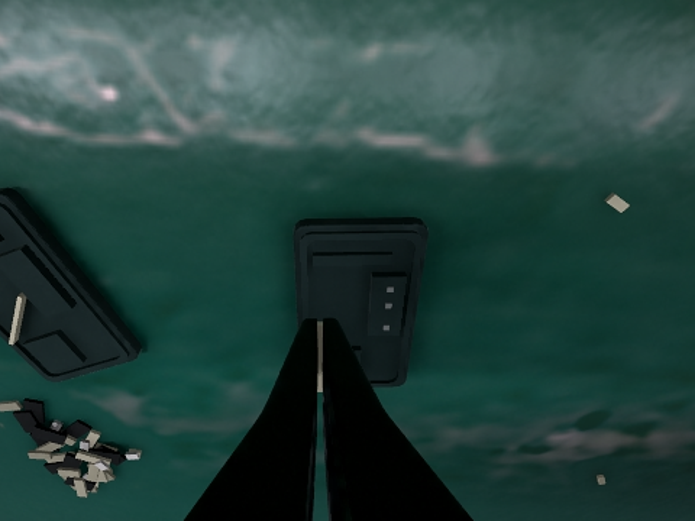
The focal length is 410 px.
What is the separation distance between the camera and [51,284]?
11.6cm

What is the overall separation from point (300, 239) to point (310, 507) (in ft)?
0.221

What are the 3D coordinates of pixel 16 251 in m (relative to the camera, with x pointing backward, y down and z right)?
(-0.109, -0.003, -0.095)

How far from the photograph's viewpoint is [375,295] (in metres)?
0.127

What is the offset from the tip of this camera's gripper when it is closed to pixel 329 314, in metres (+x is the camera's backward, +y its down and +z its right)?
(-0.036, 0.000, 0.001)

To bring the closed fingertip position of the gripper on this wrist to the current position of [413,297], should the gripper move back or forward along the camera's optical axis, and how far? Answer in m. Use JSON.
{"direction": "forward", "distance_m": 0.033}

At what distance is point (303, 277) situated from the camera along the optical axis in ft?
0.403

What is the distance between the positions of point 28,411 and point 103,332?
0.212 ft

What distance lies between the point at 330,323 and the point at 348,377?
21 millimetres

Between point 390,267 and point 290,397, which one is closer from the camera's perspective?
point 290,397

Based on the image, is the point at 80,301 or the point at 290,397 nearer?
the point at 290,397

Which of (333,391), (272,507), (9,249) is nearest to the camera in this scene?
(272,507)

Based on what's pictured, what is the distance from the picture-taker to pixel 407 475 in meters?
0.050

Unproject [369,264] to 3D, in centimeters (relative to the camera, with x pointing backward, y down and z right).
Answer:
(-12.1, 0.1, 0.6)

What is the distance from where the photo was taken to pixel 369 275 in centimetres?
12.6

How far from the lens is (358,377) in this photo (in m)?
0.070

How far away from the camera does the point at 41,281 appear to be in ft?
0.378

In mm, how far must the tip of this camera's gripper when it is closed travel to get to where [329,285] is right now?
32

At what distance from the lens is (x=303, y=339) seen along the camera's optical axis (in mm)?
82

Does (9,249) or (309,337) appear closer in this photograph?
(309,337)

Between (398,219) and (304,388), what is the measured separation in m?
0.067

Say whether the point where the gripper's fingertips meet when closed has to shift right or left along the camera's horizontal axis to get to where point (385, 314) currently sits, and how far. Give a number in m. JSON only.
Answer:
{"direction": "right", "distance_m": 0.019}

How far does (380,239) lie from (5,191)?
10.6 centimetres

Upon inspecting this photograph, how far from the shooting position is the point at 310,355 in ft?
0.249

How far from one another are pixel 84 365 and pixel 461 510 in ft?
0.465

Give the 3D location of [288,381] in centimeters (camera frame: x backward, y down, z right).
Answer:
(-6.8, 2.0, -1.0)

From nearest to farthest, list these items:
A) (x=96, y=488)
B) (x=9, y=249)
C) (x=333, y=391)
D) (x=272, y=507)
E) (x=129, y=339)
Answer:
(x=272, y=507), (x=333, y=391), (x=9, y=249), (x=129, y=339), (x=96, y=488)
